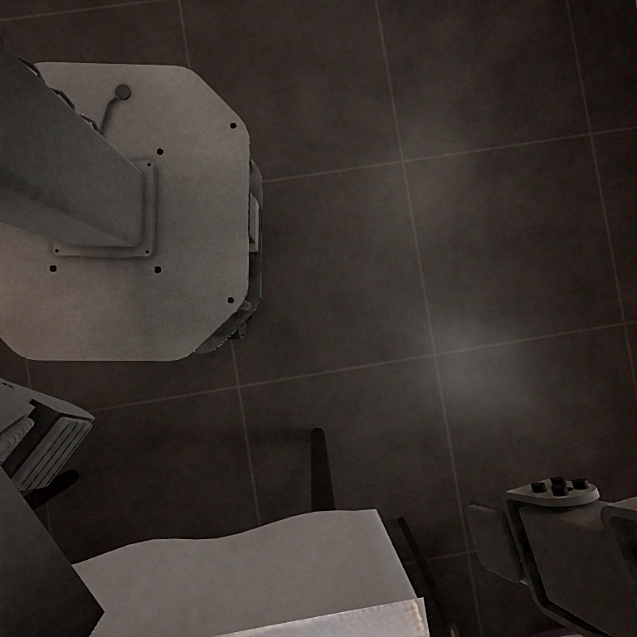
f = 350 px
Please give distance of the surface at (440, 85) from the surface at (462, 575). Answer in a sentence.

The distance separating the surface at (440, 85) and the surface at (462, 575) is roughly 58.8 inches.

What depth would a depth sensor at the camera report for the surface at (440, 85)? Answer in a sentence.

The range from the camera to the surface at (440, 85) is 42.5 inches.

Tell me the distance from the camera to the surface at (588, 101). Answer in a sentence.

The surface at (588, 101) appears at a camera distance of 43.0 inches.

